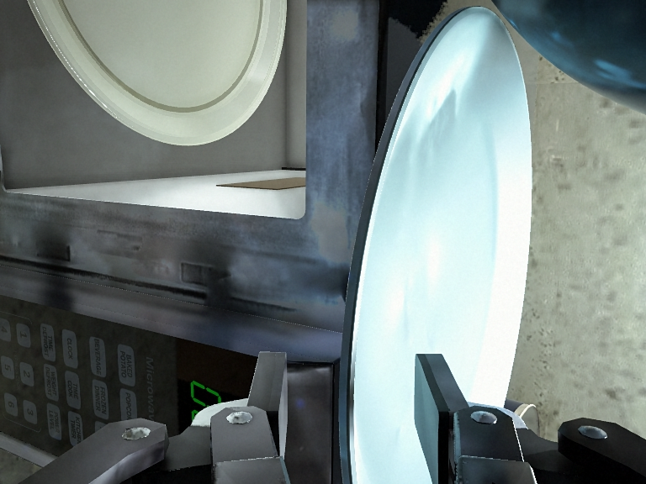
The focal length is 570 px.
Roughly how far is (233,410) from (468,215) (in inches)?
7.62

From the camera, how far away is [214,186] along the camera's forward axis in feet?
1.199

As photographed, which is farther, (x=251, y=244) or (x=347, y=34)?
(x=251, y=244)

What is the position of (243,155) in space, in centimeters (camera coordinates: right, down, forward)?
(-7.2, -7.9, 51.1)

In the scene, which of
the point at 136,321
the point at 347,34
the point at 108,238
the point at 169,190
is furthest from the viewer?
the point at 169,190

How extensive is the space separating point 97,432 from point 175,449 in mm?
15

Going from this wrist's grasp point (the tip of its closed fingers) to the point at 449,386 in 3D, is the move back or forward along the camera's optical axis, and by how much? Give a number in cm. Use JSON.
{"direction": "back", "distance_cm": 2.6}

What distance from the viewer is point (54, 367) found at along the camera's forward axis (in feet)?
0.823

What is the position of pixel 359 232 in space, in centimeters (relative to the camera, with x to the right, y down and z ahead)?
(1.0, -0.3, 14.7)

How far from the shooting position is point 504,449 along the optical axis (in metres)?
0.102

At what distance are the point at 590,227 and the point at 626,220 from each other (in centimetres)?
2.7

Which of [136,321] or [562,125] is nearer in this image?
[136,321]

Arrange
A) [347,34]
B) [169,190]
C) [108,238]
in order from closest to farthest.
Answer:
[347,34] < [108,238] < [169,190]

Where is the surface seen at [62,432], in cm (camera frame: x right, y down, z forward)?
(-11.7, 8.6, 25.5)

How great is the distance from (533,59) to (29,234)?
14.11 inches

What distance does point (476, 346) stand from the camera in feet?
1.043

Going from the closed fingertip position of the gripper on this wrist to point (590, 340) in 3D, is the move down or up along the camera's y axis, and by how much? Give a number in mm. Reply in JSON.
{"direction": "down", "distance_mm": 45}

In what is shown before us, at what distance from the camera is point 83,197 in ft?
0.952

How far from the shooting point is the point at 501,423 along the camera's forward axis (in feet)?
0.368

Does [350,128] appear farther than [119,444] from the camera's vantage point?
Yes

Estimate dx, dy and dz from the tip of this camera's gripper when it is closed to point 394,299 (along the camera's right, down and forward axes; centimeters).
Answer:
(1.9, -2.0, 4.9)

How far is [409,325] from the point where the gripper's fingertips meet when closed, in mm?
71

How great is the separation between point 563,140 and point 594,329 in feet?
0.540

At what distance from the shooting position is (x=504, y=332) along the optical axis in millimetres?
336

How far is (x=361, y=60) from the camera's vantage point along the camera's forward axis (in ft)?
0.645

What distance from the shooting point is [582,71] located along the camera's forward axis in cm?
20.1

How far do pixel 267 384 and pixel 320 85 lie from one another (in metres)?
0.116
